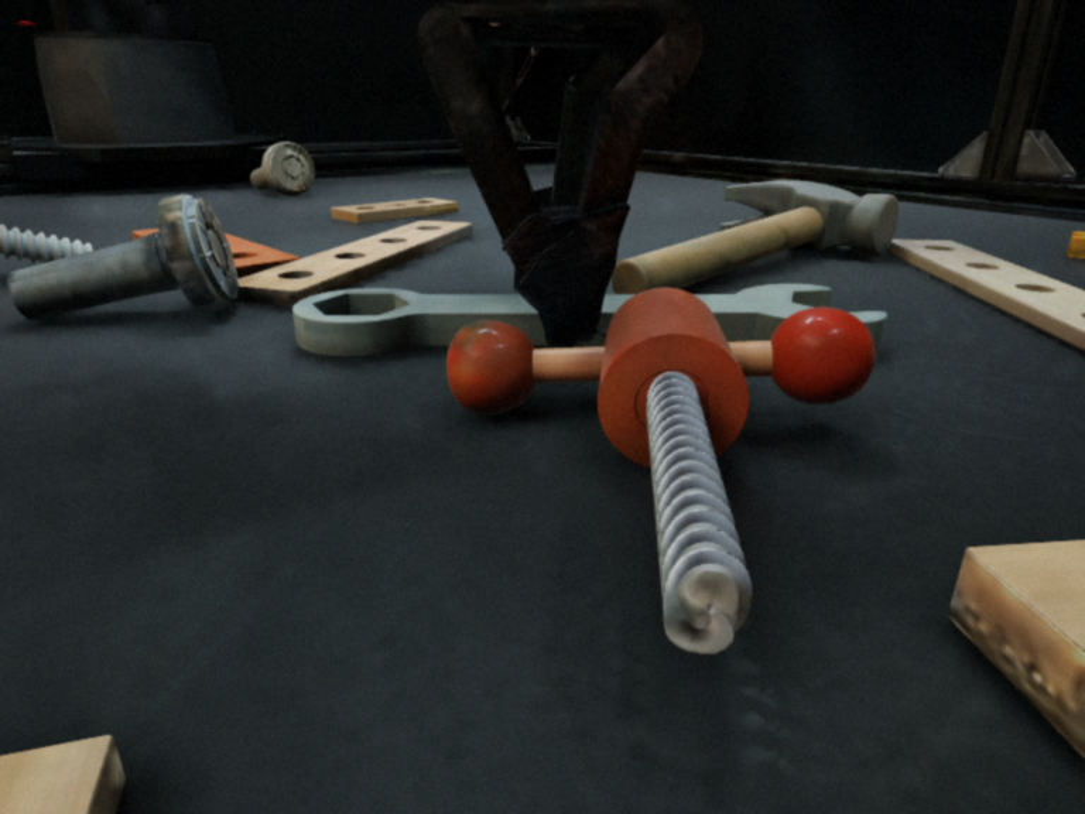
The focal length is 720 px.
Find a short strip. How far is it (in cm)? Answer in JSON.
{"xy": [363, 211], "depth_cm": 39.9}
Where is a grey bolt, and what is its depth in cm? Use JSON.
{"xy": [195, 243], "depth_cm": 20.9}
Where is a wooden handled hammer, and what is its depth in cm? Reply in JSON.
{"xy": [839, 215], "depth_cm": 31.7}
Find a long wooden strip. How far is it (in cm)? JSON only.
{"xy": [329, 263], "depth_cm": 27.3}
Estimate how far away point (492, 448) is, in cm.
14.2
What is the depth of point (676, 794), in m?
0.071
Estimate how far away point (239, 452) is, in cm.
14.0
